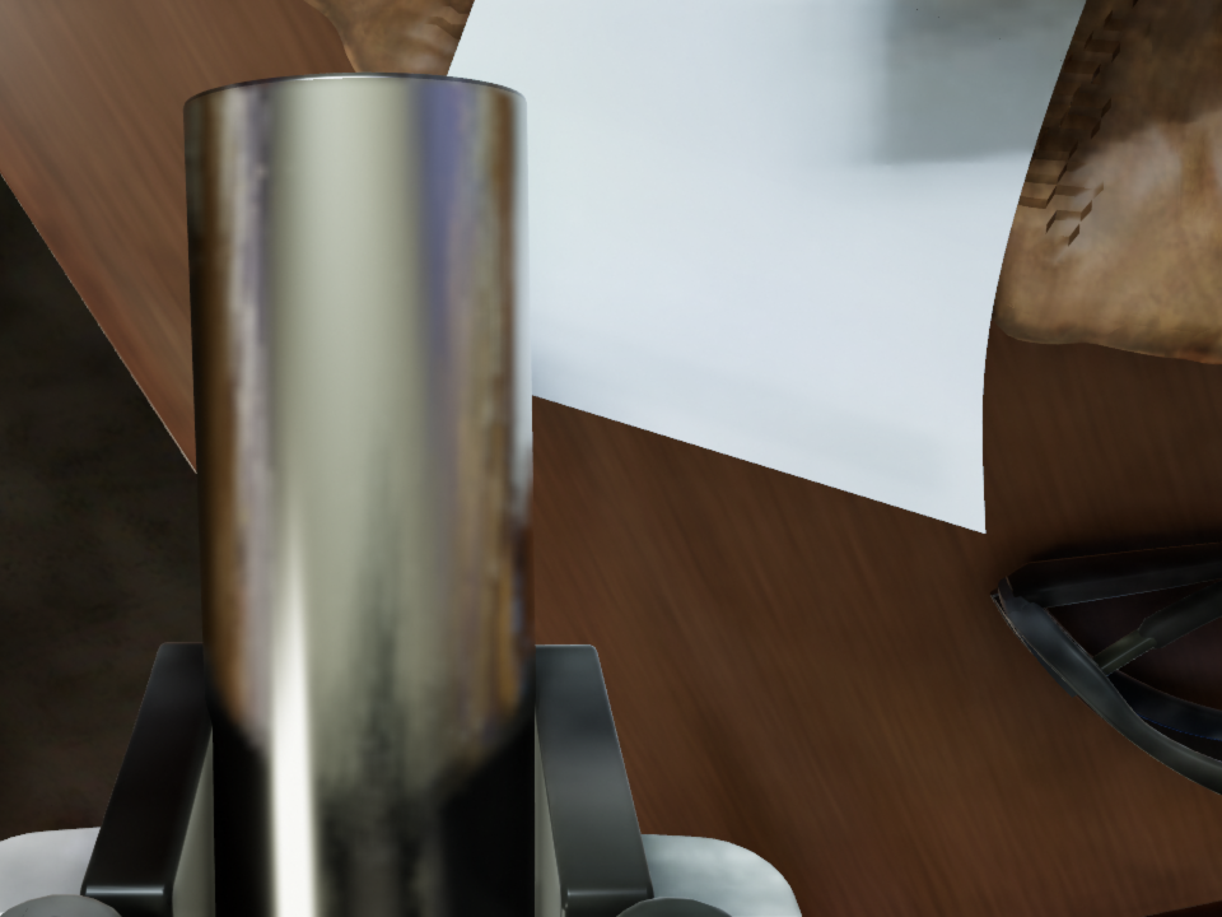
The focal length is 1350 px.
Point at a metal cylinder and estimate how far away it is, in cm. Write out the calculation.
Pixel: (309, 538)
Opposite edges: (197, 498), (533, 493)
Apparent size = sqrt((533 - 197)**2 + (498 - 493)**2) = 336 px
Actual size ~ 3.0 cm
Distance = focal length * actual size / apparent size = 1350 * 3.0 / 336 = 12.1 cm
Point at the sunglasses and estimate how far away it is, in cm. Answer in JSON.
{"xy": [1043, 586], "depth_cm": 24.9}
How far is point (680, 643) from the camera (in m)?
0.28
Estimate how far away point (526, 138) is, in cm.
12.2
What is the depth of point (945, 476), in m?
0.16
